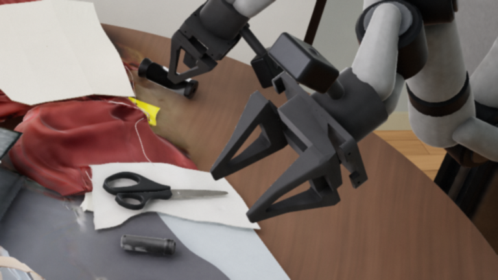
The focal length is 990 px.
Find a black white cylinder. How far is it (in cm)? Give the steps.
Pixel: (187, 89)
Endpoints: (139, 65), (196, 91)
Apparent span = √((196 - 139)² + (91 - 65)²) = 63 px
Real span ≈ 8.6 cm
Distance = focal length × real span / apparent span = 990 × 8.6 / 63 = 135.1 cm
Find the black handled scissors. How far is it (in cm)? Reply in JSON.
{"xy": [155, 191], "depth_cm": 116.5}
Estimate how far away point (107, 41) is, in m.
1.311
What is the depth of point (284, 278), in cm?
112.9
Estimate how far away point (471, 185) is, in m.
1.487
